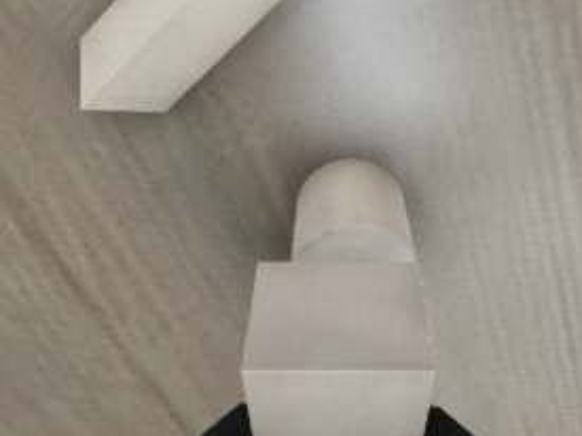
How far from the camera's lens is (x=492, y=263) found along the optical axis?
16.1 cm

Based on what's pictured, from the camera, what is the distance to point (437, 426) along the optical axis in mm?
105

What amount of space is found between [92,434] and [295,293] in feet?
0.484

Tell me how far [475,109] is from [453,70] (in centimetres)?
1.2

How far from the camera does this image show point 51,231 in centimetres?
16.5

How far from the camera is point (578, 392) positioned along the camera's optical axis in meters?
0.189

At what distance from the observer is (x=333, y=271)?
98 millimetres

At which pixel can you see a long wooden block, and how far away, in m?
[371,390], 0.089 m

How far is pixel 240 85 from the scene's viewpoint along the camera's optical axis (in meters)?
0.135

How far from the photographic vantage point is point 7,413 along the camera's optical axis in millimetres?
209

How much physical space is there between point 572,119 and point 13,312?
0.560 ft

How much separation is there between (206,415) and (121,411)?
0.028m

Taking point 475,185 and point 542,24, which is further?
point 475,185

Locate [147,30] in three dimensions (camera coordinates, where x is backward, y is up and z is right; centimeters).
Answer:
(-10.8, 3.8, -2.8)

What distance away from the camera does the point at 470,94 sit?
132 millimetres

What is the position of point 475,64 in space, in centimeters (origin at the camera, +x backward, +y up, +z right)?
(-12.7, 3.8, 4.6)
